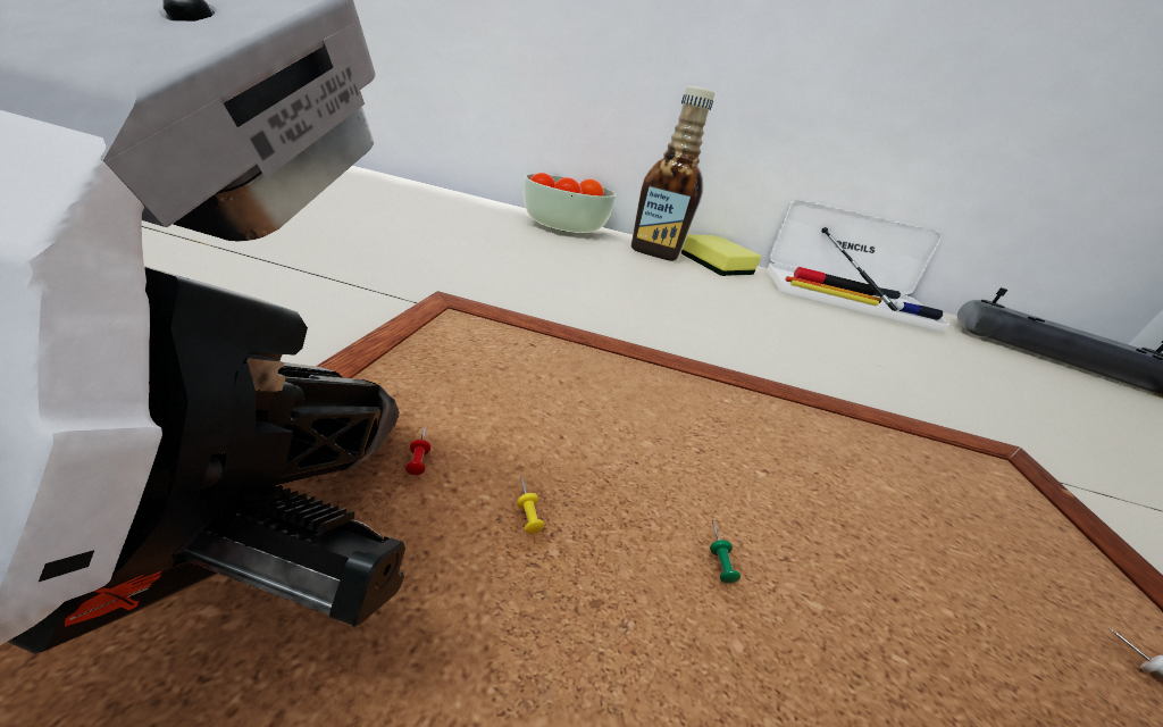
[request] The dark sauce bottle at (675,207) — how wide is it in reality? In millimeters, please. Answer in JSON.
[reply] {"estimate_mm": 72}
